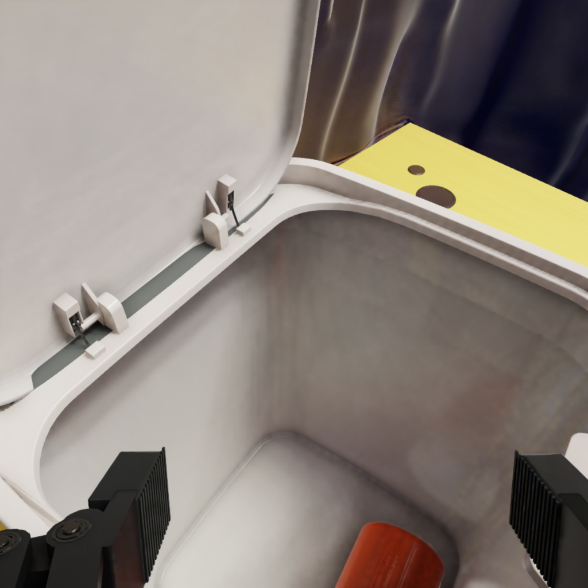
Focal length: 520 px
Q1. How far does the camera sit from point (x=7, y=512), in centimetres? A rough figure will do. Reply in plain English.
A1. In camera coordinates, point (x=7, y=512) has a depth of 16 cm.

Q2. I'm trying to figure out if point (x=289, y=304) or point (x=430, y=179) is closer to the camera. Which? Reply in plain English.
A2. Between point (x=289, y=304) and point (x=430, y=179), the one that comes first in depth is point (x=289, y=304).

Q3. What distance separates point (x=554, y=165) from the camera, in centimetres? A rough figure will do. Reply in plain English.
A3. From where the picture was taken, point (x=554, y=165) is about 102 cm away.

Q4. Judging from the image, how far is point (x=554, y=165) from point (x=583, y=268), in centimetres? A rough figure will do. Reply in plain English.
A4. From point (x=554, y=165) to point (x=583, y=268) it is 91 cm.

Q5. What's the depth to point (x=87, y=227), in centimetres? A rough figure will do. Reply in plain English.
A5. The scene depth at point (x=87, y=227) is 19 cm.

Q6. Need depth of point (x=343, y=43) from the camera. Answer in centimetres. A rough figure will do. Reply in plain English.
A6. The distance from the camera to point (x=343, y=43) comes out to 55 cm.

